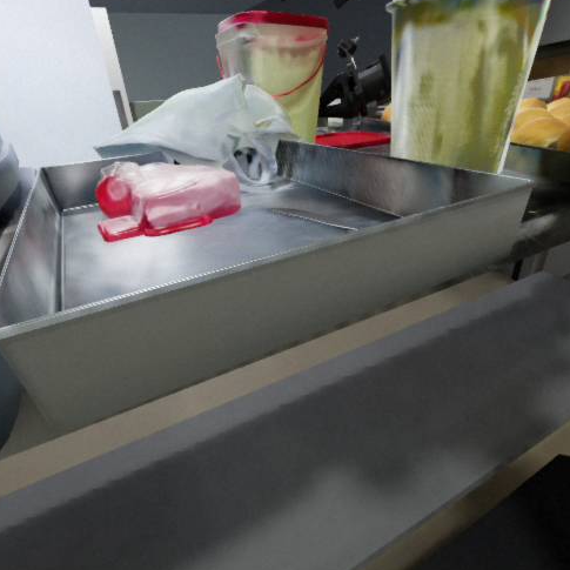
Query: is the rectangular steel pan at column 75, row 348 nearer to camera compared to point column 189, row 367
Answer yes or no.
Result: Yes
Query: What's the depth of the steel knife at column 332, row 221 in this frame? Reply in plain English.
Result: 0.347 meters, roughly.
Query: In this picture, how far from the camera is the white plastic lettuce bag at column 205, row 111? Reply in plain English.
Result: 0.507 meters from the camera.
